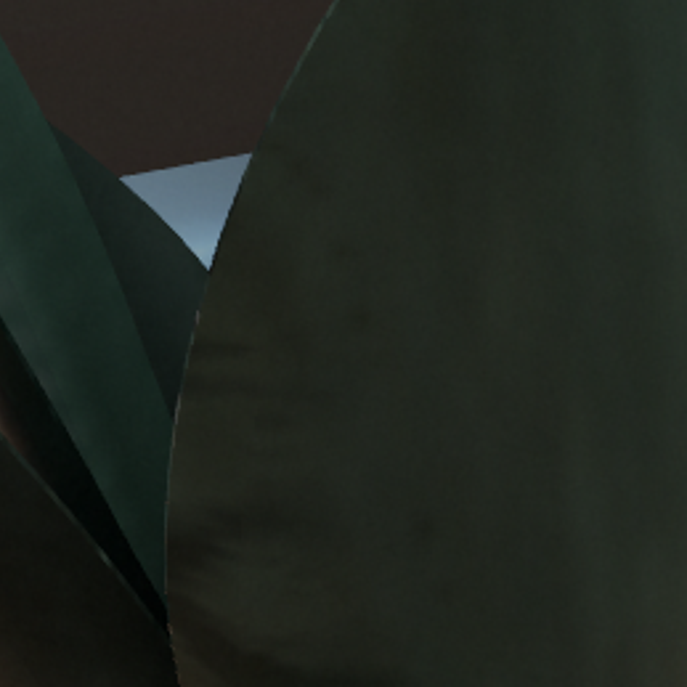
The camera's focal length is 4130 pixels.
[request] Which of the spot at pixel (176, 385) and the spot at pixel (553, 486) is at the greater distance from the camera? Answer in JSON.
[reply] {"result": "spot at pixel (176, 385)"}
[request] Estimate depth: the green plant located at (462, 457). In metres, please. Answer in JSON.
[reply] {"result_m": 0.317}
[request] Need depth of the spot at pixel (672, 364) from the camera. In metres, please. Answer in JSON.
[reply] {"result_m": 0.320}
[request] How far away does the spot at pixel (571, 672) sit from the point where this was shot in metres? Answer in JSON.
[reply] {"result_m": 0.339}
